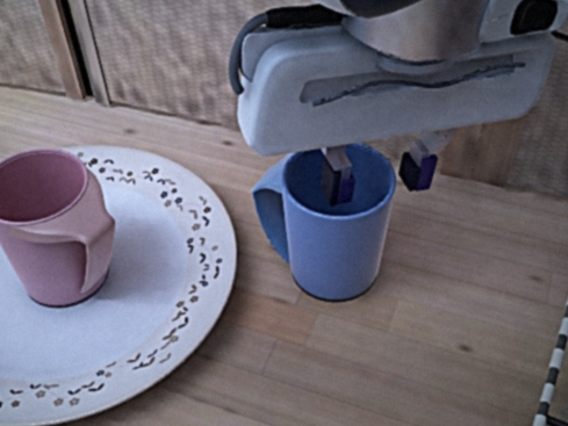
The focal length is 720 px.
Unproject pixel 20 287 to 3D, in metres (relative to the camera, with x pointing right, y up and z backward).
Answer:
(-0.205, -0.058, -0.561)

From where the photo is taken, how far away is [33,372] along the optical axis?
505 millimetres

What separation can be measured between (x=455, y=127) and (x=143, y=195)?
10.86 inches

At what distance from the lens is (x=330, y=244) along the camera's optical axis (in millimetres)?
495

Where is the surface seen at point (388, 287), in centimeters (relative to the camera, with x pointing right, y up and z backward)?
(8.1, -5.8, -56.0)

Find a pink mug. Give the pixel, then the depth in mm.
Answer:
(31, 217), 553 mm

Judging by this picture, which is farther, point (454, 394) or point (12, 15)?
point (12, 15)

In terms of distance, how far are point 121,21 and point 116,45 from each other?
2.9 cm

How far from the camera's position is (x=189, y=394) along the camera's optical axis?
0.50 meters

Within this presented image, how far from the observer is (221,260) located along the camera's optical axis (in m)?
0.55

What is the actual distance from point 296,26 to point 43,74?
1.311 feet

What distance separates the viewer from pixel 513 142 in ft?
1.93

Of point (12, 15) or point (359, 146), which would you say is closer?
point (359, 146)

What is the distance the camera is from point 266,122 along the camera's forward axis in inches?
16.63

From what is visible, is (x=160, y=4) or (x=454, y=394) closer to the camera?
(x=454, y=394)

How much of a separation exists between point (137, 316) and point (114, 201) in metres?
0.12

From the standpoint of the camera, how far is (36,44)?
0.69 m

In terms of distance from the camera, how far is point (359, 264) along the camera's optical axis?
517 mm
